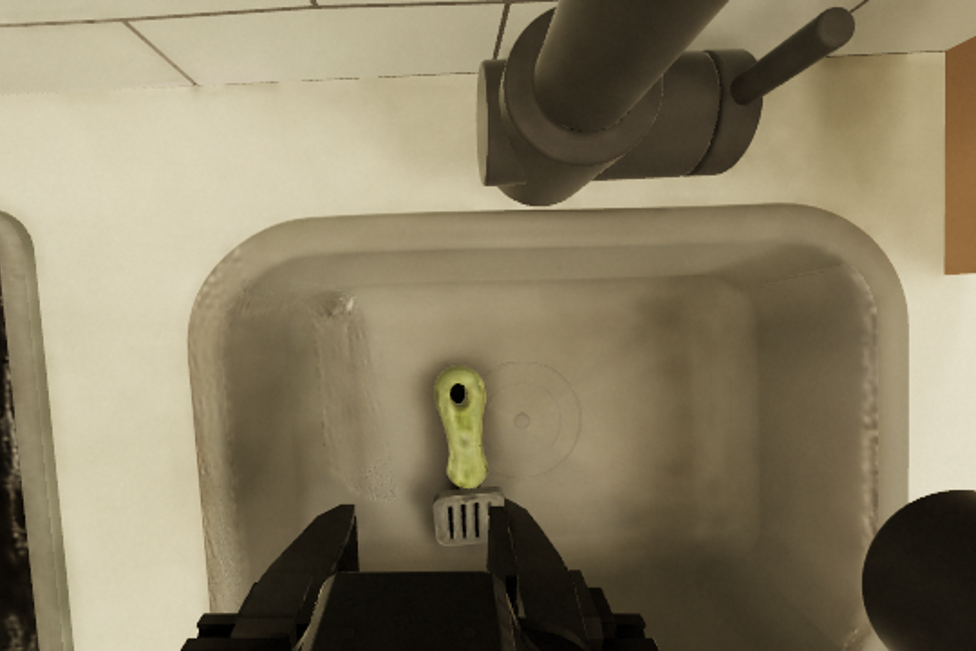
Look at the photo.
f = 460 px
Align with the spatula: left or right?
Right
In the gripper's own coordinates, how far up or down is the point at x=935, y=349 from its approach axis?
4.8 cm up
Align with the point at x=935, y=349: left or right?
Right
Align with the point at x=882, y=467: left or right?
Right
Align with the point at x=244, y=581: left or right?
Left
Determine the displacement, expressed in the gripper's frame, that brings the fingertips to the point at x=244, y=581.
6.4 cm left, 3.0 cm down, 1.1 cm forward
